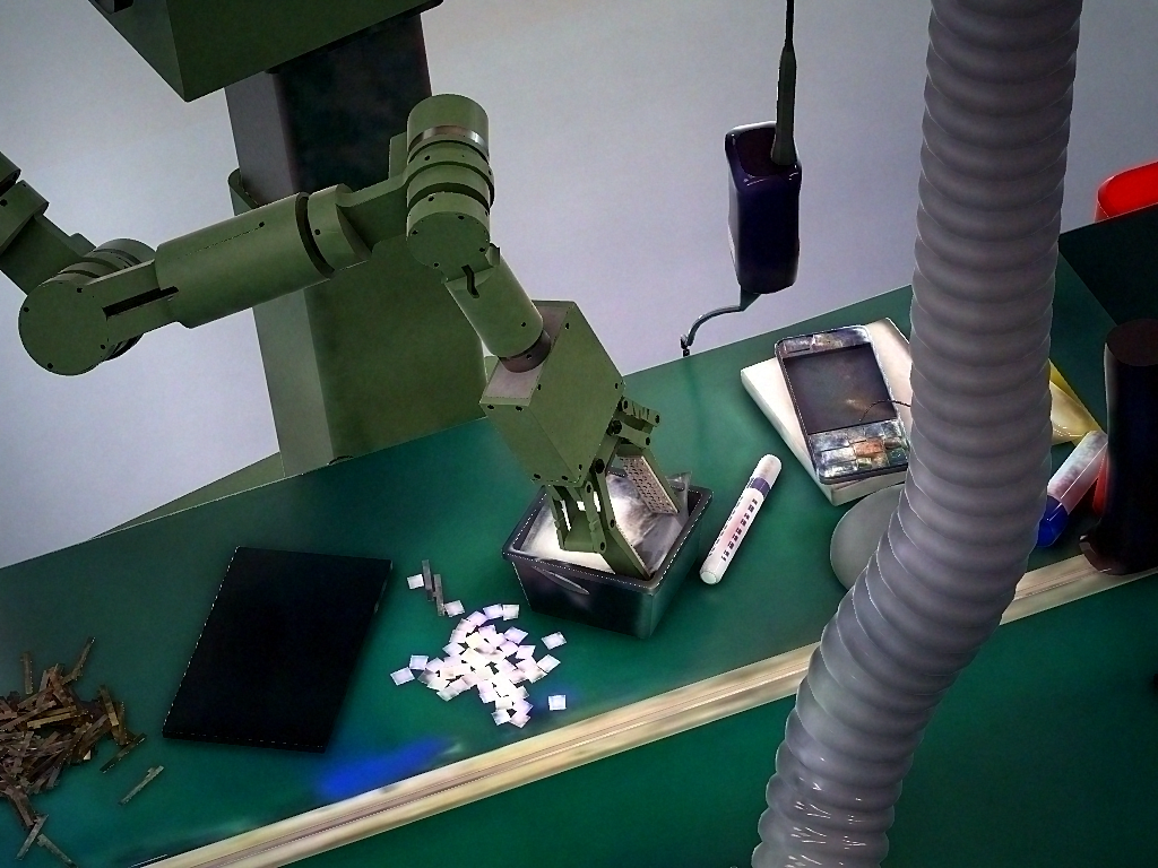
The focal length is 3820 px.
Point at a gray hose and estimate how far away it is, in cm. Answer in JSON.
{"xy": [969, 298], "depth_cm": 211.2}
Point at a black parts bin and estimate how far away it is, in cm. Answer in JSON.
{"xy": [616, 609], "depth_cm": 276.3}
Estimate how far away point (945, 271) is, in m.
2.11
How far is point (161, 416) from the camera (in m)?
4.17
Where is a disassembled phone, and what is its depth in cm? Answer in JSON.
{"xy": [837, 436], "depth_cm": 288.5}
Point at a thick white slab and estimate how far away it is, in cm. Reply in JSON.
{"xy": [775, 407], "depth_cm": 292.8}
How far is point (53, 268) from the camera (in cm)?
269.4
